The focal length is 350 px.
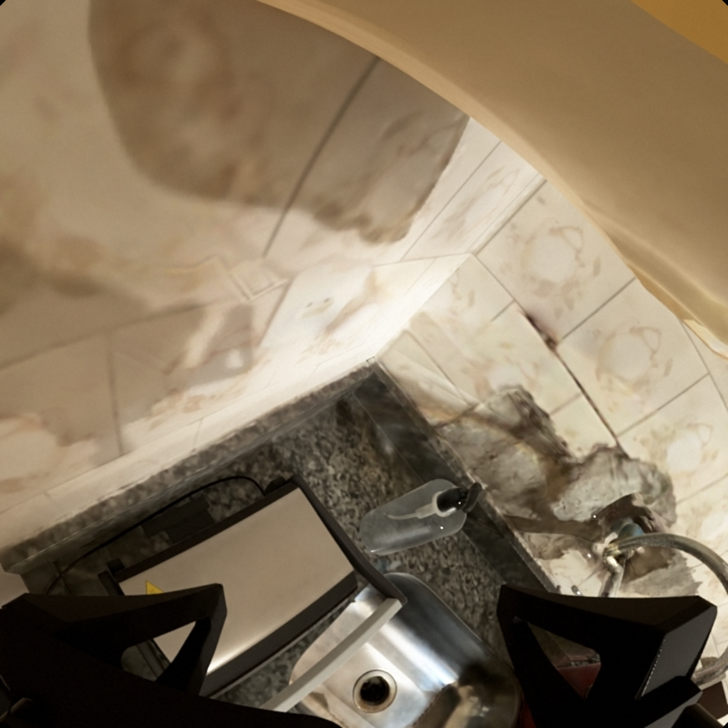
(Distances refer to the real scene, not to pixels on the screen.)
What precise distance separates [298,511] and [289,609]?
0.367 feet

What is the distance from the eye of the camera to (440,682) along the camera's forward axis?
502 millimetres

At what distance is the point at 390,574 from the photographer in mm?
484

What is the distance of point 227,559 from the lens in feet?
0.959

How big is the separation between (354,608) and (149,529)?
0.409 meters

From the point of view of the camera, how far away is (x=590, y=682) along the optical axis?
0.334 meters

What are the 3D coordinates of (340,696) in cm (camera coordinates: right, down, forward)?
(-4.2, 58.2, 42.1)

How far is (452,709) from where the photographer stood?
0.464 m

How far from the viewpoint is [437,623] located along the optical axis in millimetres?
495

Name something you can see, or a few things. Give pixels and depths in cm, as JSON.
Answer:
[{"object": "black power cord", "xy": [132, 527], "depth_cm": 31.8}, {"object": "metal tap spout", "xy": [693, 549], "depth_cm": 24.4}, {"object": "clear soap bottle", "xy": [403, 522], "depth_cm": 41.1}]

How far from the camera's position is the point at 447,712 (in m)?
0.459

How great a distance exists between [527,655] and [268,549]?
30.6cm

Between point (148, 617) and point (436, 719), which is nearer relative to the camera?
point (148, 617)

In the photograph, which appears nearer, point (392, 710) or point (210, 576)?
point (210, 576)

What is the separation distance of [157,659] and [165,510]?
0.619ft

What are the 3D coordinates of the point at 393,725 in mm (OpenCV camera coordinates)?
(56, 685, 412)

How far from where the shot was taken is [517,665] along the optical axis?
2.99 inches

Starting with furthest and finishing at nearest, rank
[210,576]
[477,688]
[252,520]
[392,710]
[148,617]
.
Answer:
[477,688] > [392,710] > [252,520] > [210,576] > [148,617]
